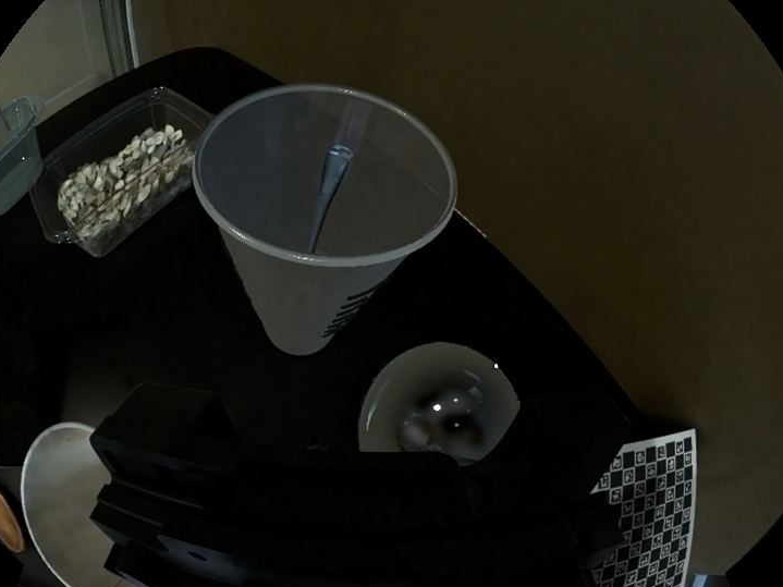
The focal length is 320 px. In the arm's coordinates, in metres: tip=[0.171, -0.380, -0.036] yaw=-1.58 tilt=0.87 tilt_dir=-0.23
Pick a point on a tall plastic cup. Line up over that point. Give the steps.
Tall plastic cup: at (410, 171)
Where the gripper would land: (358, 449)
Error right in the image ≈ -0.002 m
Error up in the image ≈ 0.121 m
Image right, in the arm's axes = (cos(yaw), sin(yaw)) = (cos(-1.58), sin(-1.58)) = (-0.009, -1.000)
Image up, in the arm's axes = (-sin(yaw), cos(yaw)) = (1.000, -0.009)
Move = error right · image right + error up · image up = -0.002 · (-0.009, -1.000) + 0.121 · (1.000, -0.009) = (0.121, 0.001) m
Target = tip + move = (0.171, -0.380) + (0.121, 0.001) = (0.292, -0.379) m
Distance to move = √(0.121² + 0.001²) = 0.121 m
Already lined up (within 0.02 m)? 0.121 ≥ 0.02, so no
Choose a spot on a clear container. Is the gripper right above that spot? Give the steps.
Clear container: at (119, 216)
Where the gripper would land: (358, 449)
Error right in the image ≈ -0.221 m
Error up in the image ≈ 0.159 m
Image right, in the arm's axes = (cos(yaw), sin(yaw)) = (cos(-1.58), sin(-1.58)) = (-0.009, -1.000)
Image up, in the arm's axes = (-sin(yaw), cos(yaw)) = (1.000, -0.009)
Move = error right · image right + error up · image up = -0.221 · (-0.009, -1.000) + 0.159 · (1.000, -0.009) = (0.161, 0.220) m
Target = tip + move = (0.171, -0.380) + (0.161, 0.220) = (0.332, -0.160) m
Distance to move = √(0.161² + 0.220²) = 0.273 m
Lined up (within 0.02 m)? 0.273 ≥ 0.02, so no
